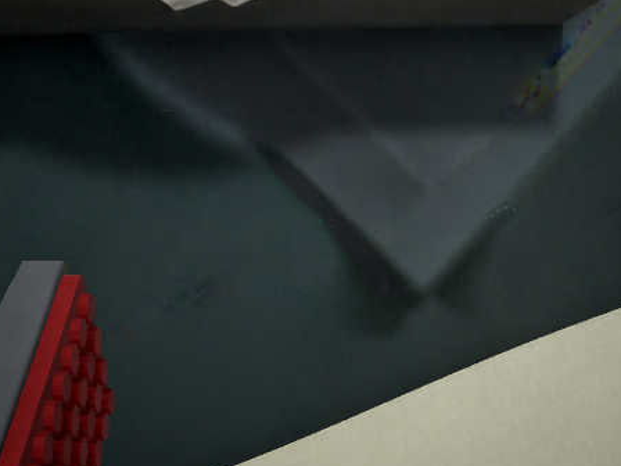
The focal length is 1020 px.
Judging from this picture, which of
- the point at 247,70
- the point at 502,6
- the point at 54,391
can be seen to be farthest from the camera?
the point at 247,70

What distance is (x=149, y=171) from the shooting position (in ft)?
0.80

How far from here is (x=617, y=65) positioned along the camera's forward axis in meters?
0.24

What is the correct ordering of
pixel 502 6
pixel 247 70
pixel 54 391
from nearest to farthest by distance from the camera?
1. pixel 54 391
2. pixel 502 6
3. pixel 247 70

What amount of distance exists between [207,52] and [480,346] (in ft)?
0.32

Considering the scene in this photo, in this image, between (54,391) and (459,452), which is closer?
(54,391)

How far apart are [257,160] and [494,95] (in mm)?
59

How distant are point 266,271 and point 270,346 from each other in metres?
0.02

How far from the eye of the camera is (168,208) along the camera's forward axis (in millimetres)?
244

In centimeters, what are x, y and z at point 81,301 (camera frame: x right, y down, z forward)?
(-2.5, 0.7, 11.3)

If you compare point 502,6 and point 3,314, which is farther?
point 502,6

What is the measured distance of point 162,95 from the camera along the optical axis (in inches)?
9.53

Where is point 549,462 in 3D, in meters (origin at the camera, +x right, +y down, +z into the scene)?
(0.058, 0.056, 0.247)

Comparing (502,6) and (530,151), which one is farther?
(530,151)

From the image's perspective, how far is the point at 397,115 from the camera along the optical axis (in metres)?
0.24

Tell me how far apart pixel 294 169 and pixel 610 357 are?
0.292 ft

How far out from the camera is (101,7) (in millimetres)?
208

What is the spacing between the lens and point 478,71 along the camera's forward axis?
0.24 metres

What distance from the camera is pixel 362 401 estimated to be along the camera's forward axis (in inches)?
9.74

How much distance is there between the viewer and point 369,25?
0.24 meters

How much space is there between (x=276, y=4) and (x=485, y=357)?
9.9 cm

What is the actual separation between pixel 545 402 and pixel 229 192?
9.1 cm

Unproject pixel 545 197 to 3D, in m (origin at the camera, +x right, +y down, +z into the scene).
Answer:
(0.057, -0.009, 0.246)
